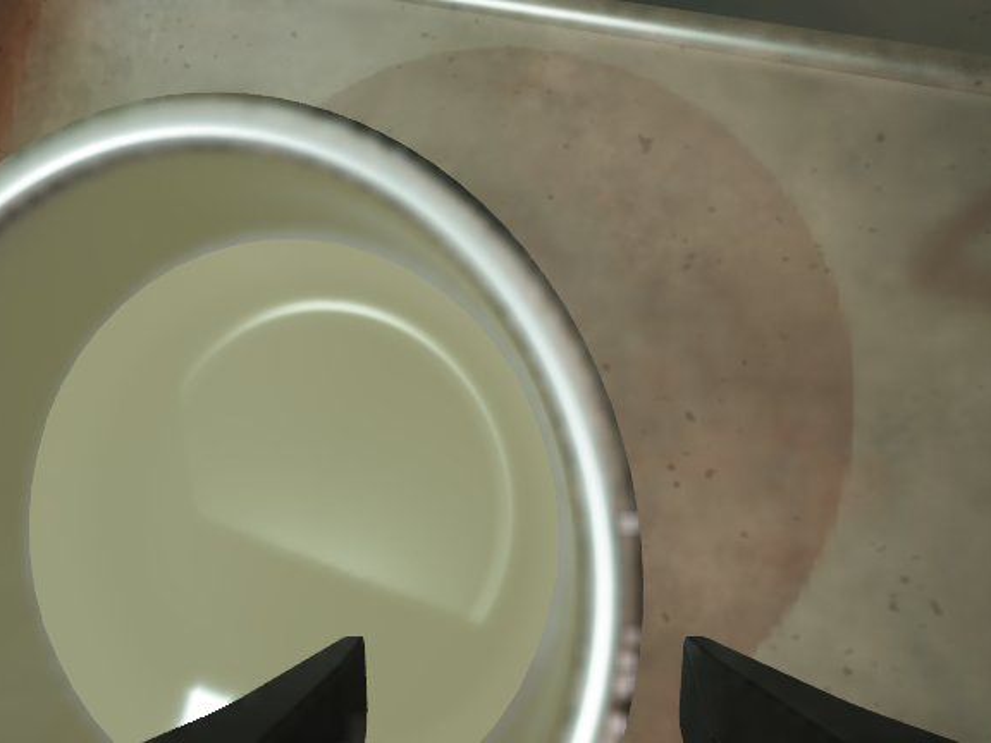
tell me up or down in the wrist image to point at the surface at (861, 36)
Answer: Up
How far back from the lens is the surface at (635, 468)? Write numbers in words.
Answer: Two hundred sixty-two millimetres
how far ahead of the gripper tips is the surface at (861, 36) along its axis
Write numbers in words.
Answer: One hundred sixty-three millimetres
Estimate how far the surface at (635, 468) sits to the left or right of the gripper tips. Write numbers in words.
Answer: Forty-eight millimetres to the right
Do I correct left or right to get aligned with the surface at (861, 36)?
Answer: Right
